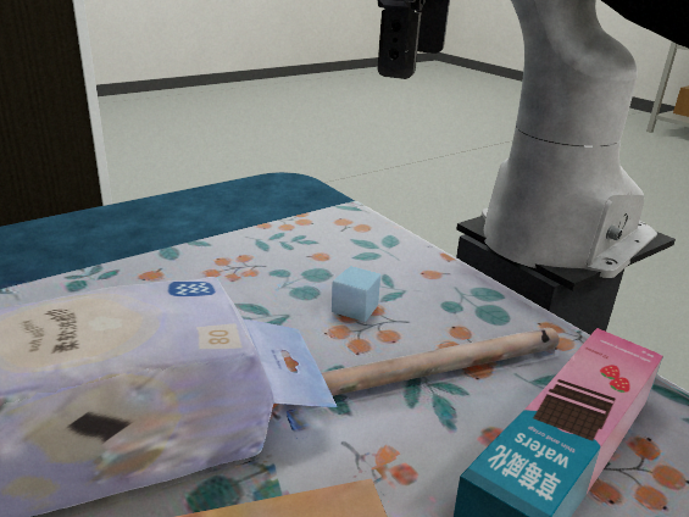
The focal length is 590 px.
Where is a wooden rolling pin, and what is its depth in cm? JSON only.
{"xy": [351, 383], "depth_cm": 46.3}
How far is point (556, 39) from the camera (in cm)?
58.4
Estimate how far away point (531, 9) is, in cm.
59.2
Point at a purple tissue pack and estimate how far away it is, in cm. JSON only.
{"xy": [98, 418], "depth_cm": 34.9}
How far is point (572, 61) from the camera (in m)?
0.580
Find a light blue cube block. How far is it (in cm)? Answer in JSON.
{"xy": [362, 301], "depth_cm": 55.2}
